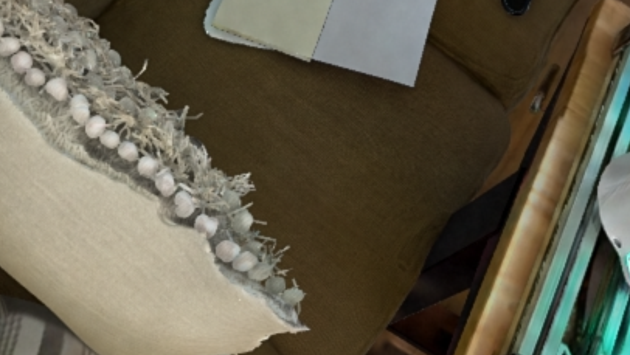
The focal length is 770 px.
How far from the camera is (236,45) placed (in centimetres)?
111.4

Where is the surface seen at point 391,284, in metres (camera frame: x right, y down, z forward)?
(0.104, 0.145, 1.049)

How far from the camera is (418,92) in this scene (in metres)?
1.159

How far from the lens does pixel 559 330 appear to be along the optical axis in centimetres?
76.5

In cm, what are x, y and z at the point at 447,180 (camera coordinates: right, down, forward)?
(19.2, 0.4, 112.2)

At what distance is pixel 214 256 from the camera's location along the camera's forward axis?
538 mm

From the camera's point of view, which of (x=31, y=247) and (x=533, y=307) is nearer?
(x=31, y=247)

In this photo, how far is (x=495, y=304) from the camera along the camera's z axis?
31.35 inches

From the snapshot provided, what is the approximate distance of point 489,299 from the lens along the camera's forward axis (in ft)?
2.612

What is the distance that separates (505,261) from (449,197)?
306 mm

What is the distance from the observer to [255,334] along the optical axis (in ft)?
1.872

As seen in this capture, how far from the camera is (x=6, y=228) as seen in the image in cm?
58.6

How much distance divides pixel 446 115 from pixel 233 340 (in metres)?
0.666

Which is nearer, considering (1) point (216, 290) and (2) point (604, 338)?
(1) point (216, 290)

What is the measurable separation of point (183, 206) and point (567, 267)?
1.446ft

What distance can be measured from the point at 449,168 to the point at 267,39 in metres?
0.323

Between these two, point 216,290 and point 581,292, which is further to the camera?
point 581,292
